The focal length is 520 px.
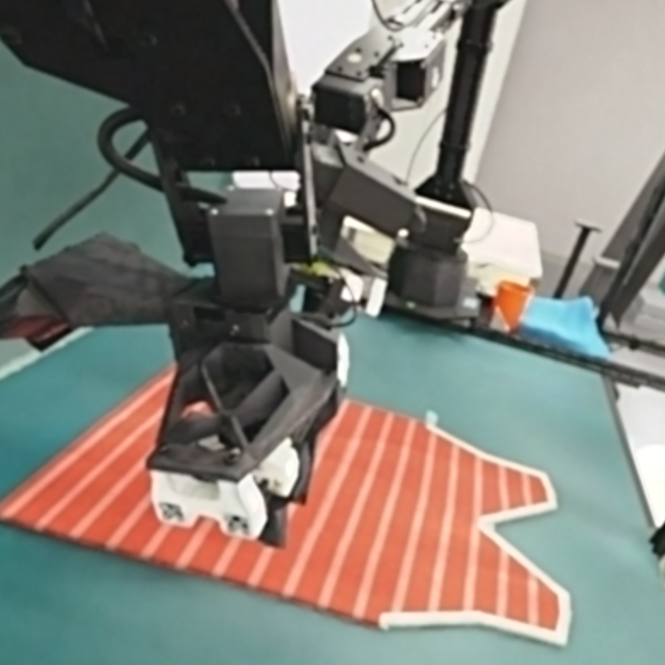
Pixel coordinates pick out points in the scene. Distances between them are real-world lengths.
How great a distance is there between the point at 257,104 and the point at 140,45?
34 mm

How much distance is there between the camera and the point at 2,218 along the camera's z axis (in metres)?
0.588

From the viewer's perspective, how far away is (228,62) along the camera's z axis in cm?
15.7

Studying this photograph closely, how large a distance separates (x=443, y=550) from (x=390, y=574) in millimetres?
57

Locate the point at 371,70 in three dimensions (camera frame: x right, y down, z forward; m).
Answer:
(0.035, -0.194, 0.457)

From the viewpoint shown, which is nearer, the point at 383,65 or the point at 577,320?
the point at 383,65

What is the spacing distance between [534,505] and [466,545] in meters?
0.104

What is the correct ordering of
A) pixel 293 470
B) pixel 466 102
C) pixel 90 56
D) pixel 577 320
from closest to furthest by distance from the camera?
pixel 90 56
pixel 293 470
pixel 466 102
pixel 577 320

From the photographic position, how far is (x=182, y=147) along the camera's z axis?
0.677 ft

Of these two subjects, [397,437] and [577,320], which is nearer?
[397,437]

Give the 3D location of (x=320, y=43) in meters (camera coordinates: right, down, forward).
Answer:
(-0.014, -0.702, 1.526)

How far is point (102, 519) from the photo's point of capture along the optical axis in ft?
1.246

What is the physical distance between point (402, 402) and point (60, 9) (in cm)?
52.1

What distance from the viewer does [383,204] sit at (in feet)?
1.177

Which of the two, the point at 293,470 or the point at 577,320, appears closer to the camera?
the point at 293,470

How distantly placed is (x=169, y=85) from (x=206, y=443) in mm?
136

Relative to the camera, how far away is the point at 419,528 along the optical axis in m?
0.417

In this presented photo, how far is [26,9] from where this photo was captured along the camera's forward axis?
142 millimetres

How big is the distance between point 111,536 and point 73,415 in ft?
0.542

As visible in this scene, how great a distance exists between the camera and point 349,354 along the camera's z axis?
705 mm

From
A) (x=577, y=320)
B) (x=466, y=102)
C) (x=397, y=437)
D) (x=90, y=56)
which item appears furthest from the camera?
(x=577, y=320)

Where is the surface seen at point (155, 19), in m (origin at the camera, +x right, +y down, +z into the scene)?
(-0.039, -0.069, 0.143)

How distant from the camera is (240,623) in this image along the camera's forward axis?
1.045 ft
